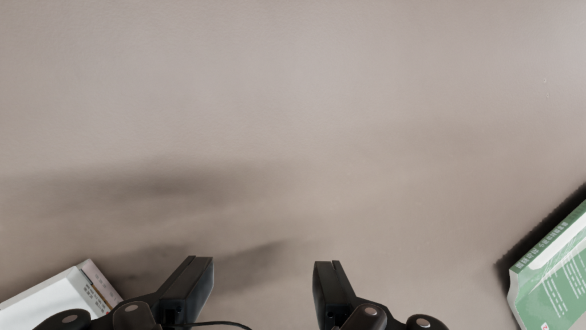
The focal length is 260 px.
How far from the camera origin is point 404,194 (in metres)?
0.274

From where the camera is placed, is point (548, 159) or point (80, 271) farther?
point (548, 159)

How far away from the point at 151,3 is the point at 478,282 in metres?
0.450

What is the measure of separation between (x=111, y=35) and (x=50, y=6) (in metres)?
0.035

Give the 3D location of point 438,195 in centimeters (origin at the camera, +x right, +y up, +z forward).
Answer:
(16.2, -3.4, 28.9)

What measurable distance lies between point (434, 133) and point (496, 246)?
184mm

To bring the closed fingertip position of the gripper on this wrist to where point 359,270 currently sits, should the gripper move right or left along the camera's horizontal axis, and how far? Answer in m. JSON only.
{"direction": "right", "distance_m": 0.087}

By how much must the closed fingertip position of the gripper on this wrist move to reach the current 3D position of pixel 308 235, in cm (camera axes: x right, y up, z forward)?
(3.3, 0.0, 7.6)

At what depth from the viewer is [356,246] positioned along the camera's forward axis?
0.867ft

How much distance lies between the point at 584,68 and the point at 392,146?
30.2 centimetres

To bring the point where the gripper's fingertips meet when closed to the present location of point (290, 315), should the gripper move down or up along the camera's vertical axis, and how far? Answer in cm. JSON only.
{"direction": "down", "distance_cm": 8.0}

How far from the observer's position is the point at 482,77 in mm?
283

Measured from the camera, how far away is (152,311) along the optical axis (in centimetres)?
11.0

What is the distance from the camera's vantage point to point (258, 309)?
24.1 centimetres

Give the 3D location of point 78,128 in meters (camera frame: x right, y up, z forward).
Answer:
(-0.148, 0.025, 0.179)

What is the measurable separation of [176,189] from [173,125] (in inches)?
1.94

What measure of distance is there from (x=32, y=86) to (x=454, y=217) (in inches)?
15.60

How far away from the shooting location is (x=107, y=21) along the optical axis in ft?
0.575

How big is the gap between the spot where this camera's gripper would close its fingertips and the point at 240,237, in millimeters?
62

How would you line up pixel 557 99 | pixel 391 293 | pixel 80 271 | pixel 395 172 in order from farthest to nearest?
pixel 557 99 > pixel 391 293 > pixel 395 172 > pixel 80 271

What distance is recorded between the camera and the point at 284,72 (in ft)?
0.711

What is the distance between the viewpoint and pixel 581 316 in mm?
420

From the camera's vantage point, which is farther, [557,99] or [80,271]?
[557,99]

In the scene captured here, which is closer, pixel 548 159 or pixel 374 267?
pixel 374 267

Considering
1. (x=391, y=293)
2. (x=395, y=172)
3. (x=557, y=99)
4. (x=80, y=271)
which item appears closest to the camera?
(x=80, y=271)

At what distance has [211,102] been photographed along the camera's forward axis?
0.203 metres

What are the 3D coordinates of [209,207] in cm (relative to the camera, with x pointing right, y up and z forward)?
(-6.9, -3.5, 21.4)
